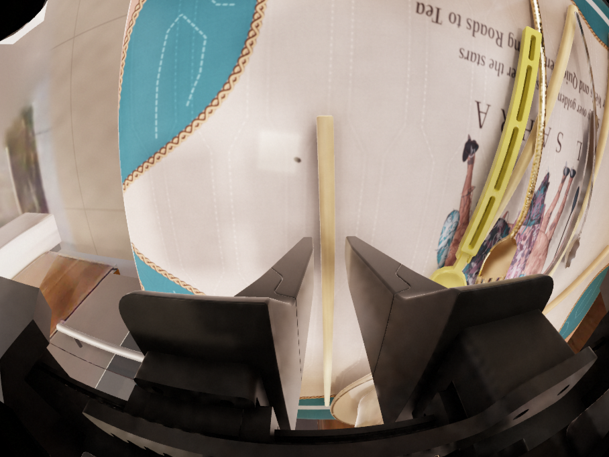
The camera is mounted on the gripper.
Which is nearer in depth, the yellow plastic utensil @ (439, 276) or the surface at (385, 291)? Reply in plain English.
It's the surface at (385, 291).
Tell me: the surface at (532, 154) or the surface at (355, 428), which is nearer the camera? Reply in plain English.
The surface at (355, 428).
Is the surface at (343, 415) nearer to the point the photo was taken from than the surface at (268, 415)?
No.
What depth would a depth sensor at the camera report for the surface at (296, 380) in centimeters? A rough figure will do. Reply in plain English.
Approximately 6cm.
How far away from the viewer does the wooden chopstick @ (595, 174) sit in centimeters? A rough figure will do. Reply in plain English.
That's 9cm.
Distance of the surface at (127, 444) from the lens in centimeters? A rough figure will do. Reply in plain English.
Somewhere near 3cm.
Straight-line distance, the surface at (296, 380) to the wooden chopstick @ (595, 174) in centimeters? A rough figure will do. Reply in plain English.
My estimate is 22cm.
